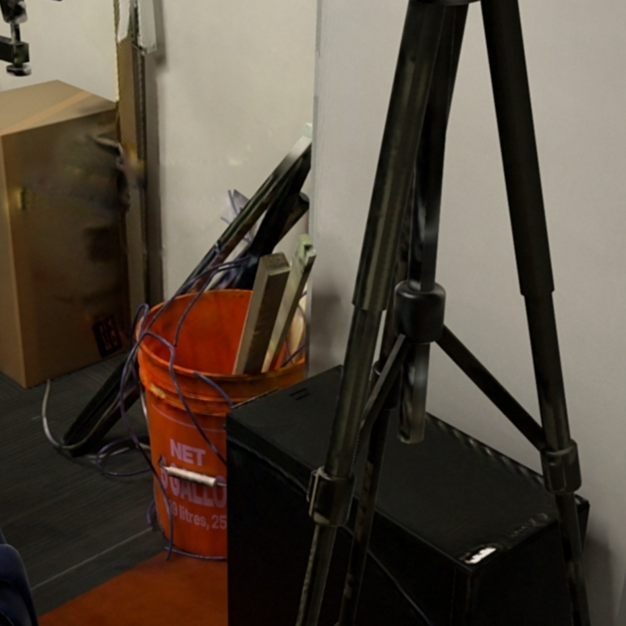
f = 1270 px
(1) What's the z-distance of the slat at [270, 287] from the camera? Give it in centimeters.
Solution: 175 cm
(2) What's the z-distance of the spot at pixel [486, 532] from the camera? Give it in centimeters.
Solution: 146 cm
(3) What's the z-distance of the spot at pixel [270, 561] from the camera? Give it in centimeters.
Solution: 171 cm
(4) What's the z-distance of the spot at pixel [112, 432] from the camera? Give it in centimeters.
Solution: 248 cm
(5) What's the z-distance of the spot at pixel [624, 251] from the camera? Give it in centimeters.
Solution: 141 cm
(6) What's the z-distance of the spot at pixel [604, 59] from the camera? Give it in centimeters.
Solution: 136 cm
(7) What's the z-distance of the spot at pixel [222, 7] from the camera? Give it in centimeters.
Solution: 225 cm
